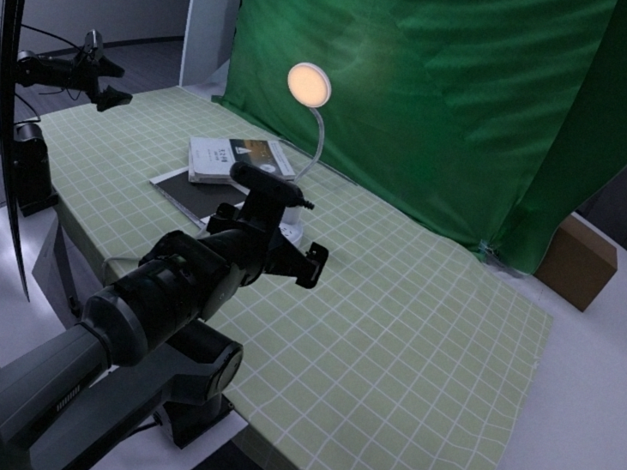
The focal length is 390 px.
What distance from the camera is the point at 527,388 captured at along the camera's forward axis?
623 mm

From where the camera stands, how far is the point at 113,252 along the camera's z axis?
25.63 inches

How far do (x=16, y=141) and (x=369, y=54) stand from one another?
2.692 feet

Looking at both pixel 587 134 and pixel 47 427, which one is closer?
pixel 47 427

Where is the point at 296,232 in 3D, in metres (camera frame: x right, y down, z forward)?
(-0.034, -0.004, 0.774)

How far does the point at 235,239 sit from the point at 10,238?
59.4 cm

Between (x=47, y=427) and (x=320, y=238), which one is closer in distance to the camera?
(x=47, y=427)

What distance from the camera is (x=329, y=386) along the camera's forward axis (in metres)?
0.549

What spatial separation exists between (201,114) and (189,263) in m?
1.047

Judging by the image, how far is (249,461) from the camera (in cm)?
108.6

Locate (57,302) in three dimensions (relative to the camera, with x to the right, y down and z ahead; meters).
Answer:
(-1.049, 0.258, 1.350)

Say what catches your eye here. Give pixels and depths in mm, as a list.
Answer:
- white electrical appliance [310,86]: 628 mm

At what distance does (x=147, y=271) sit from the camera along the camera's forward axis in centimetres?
26.3

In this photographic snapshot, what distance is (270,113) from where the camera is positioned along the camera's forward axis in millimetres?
1206

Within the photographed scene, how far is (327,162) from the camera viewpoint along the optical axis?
111.1 cm

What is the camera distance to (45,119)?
991 mm

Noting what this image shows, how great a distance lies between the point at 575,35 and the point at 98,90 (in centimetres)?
94.6

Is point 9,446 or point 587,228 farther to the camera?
point 587,228
